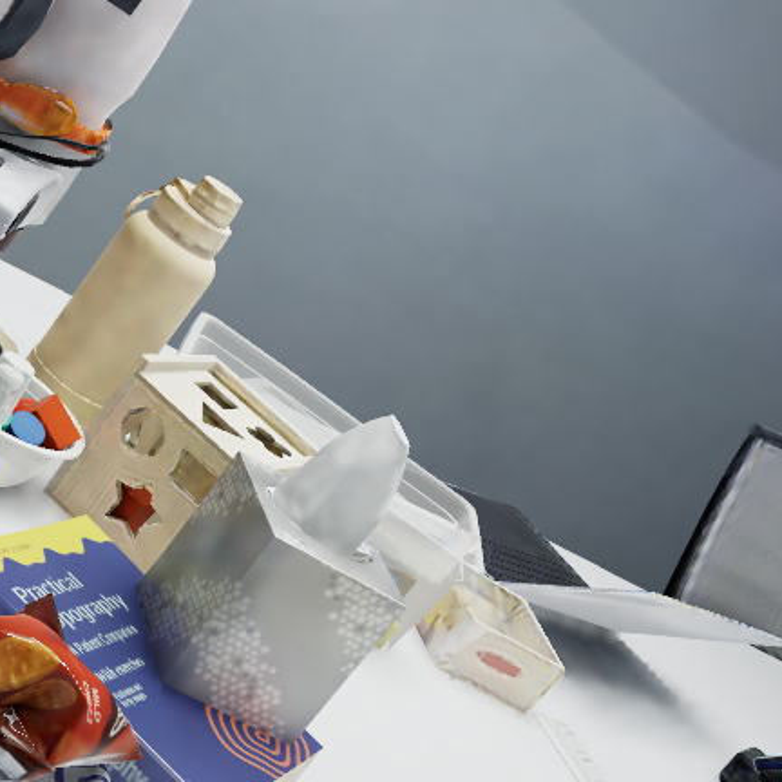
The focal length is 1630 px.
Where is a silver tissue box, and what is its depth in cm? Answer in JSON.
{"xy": [295, 618], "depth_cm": 105.5}
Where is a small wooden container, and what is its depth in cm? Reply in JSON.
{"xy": [514, 652], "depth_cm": 155.3}
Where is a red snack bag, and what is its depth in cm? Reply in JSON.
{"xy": [4, 690], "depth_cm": 87.7}
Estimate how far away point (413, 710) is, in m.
1.422
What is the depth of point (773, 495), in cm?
249.2
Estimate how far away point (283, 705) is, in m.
1.085
